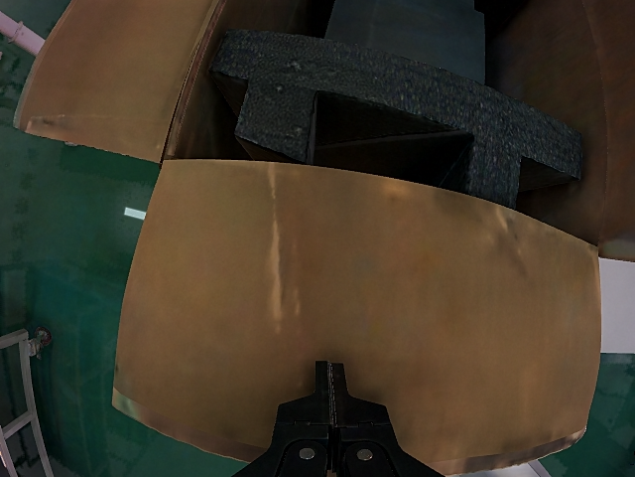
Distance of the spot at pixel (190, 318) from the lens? 119 millimeters
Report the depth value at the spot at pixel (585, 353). 121 millimeters
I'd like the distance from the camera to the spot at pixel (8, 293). 826 millimeters
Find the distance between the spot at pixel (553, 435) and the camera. 109 millimeters
